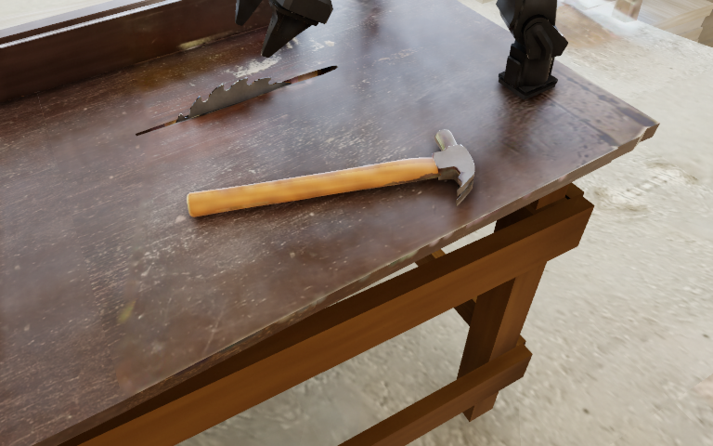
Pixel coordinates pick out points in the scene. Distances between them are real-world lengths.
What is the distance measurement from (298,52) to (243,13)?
23.2cm

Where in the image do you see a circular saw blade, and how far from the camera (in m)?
[261,85], 0.846 m

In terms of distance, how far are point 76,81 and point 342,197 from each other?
54.7 cm

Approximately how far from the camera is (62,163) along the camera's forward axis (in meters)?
0.759

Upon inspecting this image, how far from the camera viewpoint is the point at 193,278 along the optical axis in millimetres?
608

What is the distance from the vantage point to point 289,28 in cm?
64.0

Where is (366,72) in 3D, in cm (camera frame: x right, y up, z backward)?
(1.6, 24.5, -87.7)

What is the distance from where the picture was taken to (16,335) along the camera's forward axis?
56.8 cm

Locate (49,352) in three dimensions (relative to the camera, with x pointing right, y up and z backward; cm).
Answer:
(-31.5, -13.3, -55.2)

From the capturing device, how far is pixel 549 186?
68.6 centimetres

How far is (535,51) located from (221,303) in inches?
20.89

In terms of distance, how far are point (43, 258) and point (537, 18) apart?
68.8 cm

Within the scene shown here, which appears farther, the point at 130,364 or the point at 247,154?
the point at 247,154

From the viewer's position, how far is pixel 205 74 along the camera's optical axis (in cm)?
89.9

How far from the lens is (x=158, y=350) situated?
0.547 m

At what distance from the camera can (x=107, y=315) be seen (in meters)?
0.579

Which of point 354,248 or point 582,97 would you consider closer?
point 354,248

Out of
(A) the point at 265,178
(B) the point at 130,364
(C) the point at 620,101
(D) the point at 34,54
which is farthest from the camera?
(D) the point at 34,54
